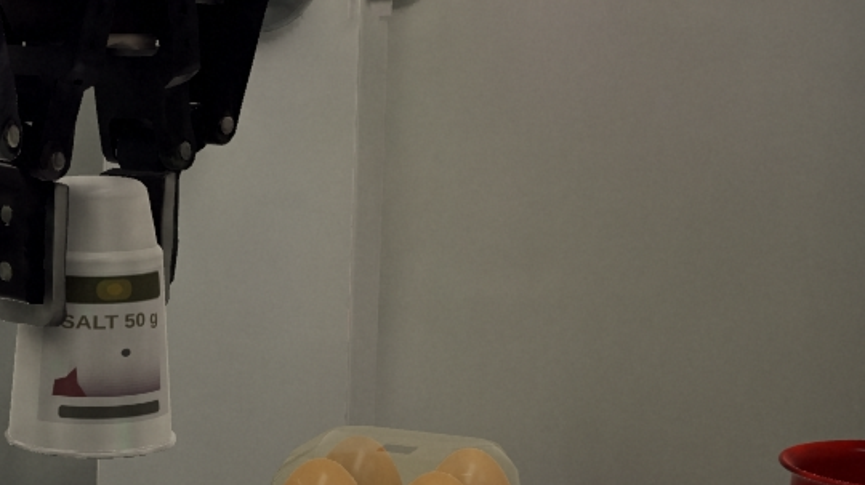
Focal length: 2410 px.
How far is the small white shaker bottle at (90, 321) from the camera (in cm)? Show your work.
True size ≈ 7.3 cm
Edges: (90, 176), (90, 459)
Size in pixels = 459 − 176 = 283 px
Distance from the camera = focal length × true size / size in pixels = 2410 × 7.3 / 283 = 62.2 cm
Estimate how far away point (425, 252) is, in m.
1.537
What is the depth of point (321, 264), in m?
1.354
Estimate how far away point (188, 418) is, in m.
1.407
